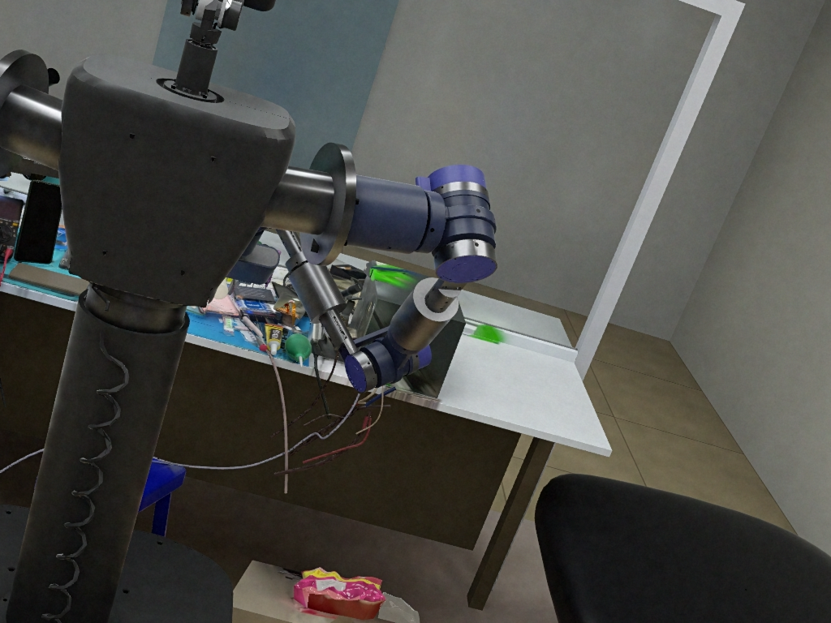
1. What would the pink plastic package at (366, 603) measure tip to tip? (in meters) Answer in JSON.
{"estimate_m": 0.19}
2. From where this photo was taken, how far away is the black phone at (45, 235)? (in meters) Answer in JSON.
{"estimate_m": 2.16}
